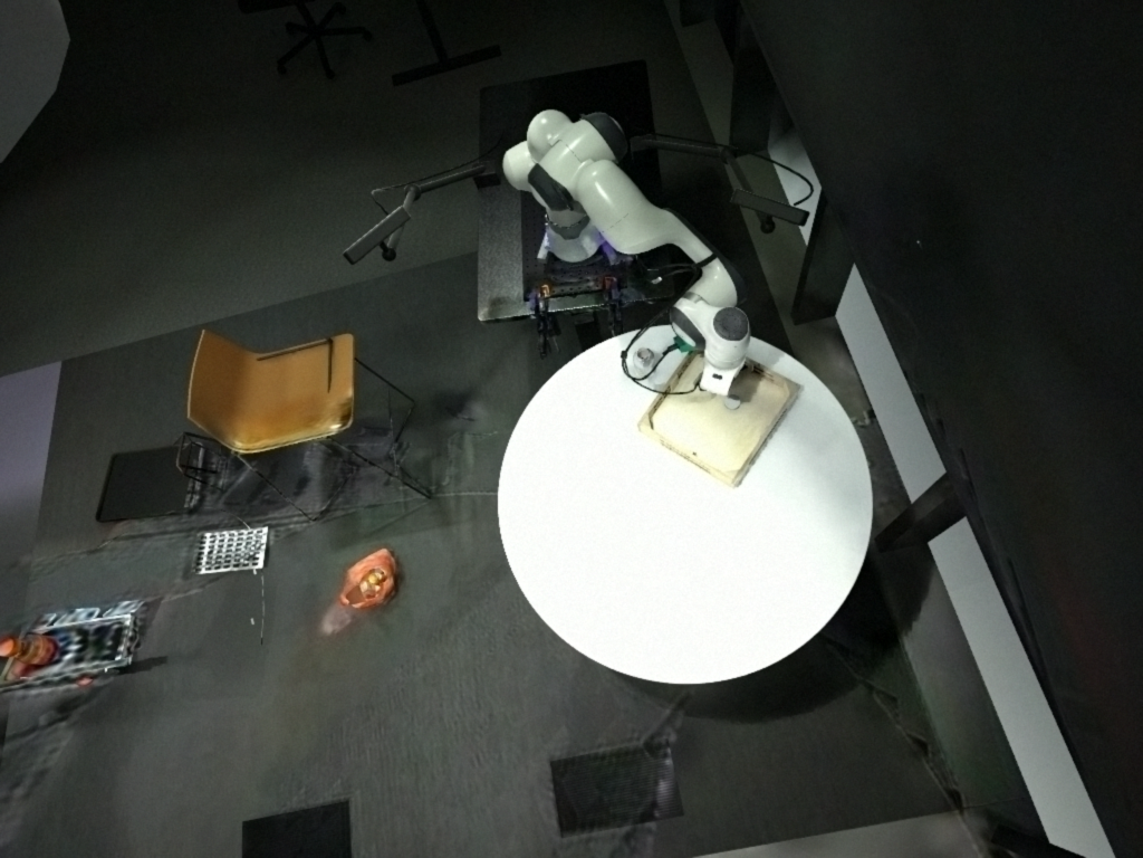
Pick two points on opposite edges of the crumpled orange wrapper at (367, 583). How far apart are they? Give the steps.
Actual span ≈ 23.1 cm
Opposite edges: (363, 608), (374, 553)
Span in pixels = √((374 − 363)² + (608 − 553)²) = 56 px
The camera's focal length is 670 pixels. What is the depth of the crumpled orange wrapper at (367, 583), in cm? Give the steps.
Distance = focal length × actual span / span in pixels = 670 × 23.1 / 56 = 276.4 cm
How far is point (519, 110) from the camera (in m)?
2.251
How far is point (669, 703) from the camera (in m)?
2.424
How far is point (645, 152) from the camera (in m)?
2.043
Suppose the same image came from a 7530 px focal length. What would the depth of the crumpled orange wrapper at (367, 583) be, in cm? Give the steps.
Distance = focal length × actual span / span in pixels = 7530 × 23.1 / 56 = 3106.1 cm
